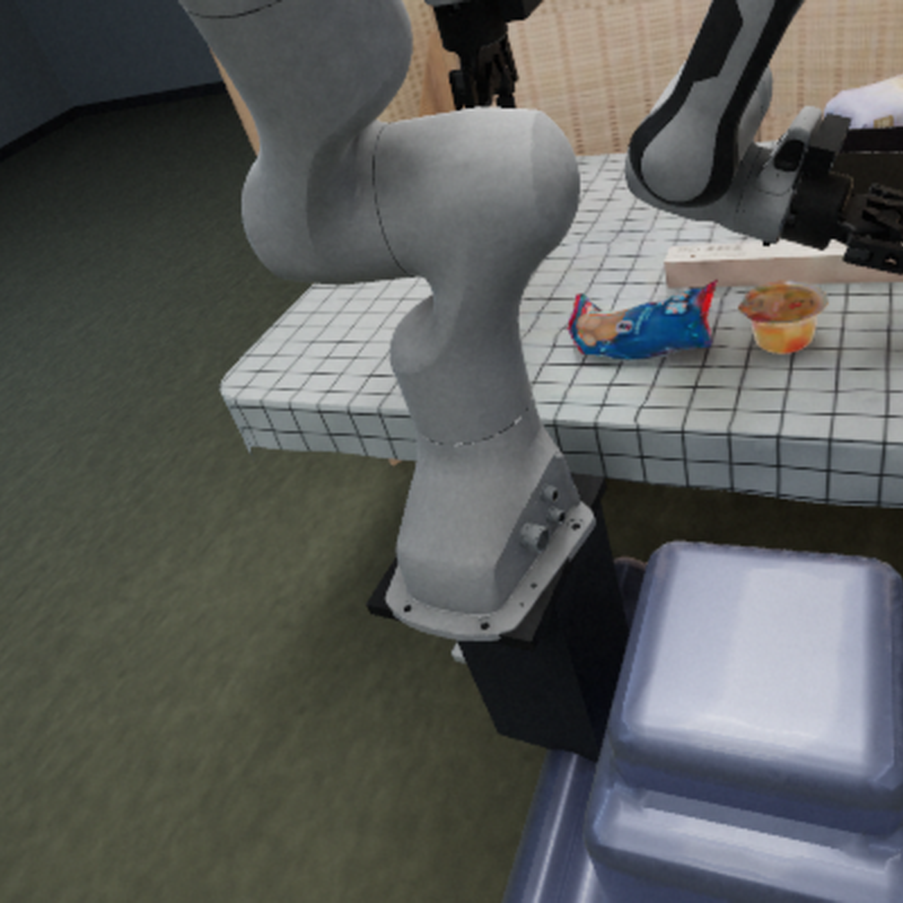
Would a 200 millimetres slot accommodate the orange fruit jelly cup at 788,317 widthwise? (Y/N)
Y
